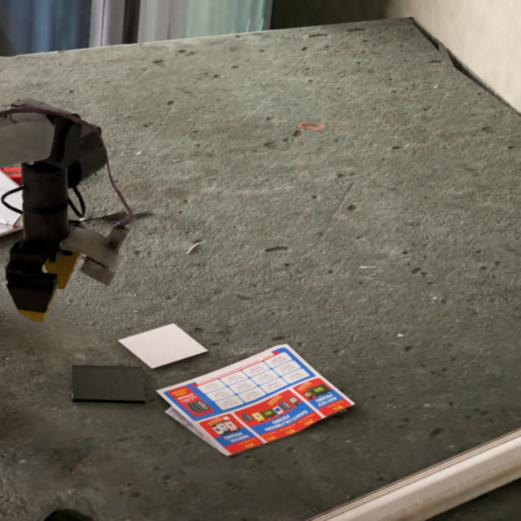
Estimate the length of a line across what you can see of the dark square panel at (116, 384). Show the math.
Real size ≈ 9.3 cm
Opposite edges: (72, 383), (144, 385)
Size in pixels = √((144 - 72)² + (385 - 383)²) = 72 px
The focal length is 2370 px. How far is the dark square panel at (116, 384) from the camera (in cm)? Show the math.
Distance from the camera = focal length · real size / size in pixels = 2370 · 9.3 / 72 = 306.1 cm
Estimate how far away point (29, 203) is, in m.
2.939
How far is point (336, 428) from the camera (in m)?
3.017
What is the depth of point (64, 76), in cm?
387.9
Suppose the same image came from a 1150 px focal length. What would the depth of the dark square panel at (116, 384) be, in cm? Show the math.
Distance from the camera = focal length · real size / size in pixels = 1150 · 9.3 / 72 = 148.5 cm
